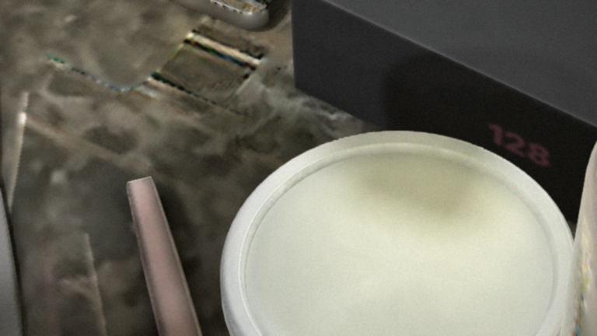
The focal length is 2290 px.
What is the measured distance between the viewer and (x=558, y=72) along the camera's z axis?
76.5 cm

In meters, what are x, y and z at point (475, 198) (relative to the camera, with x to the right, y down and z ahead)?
(0.051, 0.009, 0.661)

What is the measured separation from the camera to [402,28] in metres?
0.780

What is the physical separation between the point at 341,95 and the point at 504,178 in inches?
6.60

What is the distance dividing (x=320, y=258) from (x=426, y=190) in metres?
0.039

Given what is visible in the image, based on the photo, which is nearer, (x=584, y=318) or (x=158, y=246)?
(x=584, y=318)

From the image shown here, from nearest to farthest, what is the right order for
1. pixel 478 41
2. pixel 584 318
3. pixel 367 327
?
1. pixel 584 318
2. pixel 367 327
3. pixel 478 41

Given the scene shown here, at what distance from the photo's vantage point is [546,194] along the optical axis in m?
0.658

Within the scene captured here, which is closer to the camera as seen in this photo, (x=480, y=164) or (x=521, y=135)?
(x=480, y=164)

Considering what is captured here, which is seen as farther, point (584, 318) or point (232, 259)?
point (232, 259)

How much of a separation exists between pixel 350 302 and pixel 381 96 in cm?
18.1

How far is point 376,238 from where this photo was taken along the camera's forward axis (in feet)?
2.142

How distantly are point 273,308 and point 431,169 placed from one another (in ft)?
0.219

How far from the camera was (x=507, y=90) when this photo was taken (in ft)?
2.506

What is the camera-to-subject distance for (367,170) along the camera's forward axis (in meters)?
0.669

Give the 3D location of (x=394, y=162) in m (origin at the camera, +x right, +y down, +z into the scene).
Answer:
(0.028, -0.001, 0.670)

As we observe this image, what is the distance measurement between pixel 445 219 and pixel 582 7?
0.509 feet

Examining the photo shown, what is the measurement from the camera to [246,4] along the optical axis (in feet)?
2.795

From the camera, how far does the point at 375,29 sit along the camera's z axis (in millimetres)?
784

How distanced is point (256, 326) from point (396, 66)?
0.182 meters

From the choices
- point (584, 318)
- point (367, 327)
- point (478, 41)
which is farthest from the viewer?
point (478, 41)

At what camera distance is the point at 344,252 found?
25.59 inches

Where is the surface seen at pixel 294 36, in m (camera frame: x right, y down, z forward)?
(-0.002, -0.047, 0.814)
